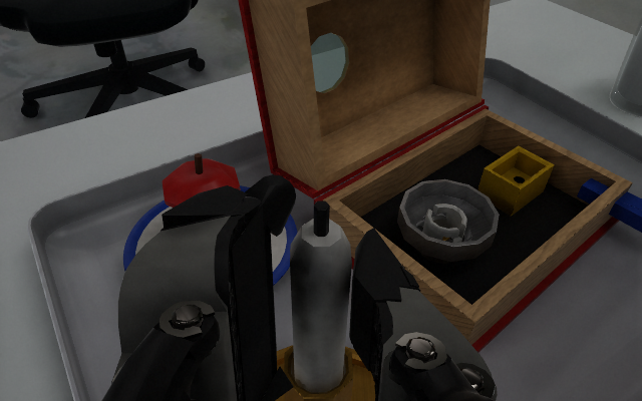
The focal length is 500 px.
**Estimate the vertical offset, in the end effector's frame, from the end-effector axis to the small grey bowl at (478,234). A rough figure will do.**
Down 7 centimeters

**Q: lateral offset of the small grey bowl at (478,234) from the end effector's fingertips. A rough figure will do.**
Right 9 centimeters

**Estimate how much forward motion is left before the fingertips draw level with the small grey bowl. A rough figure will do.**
13 centimeters

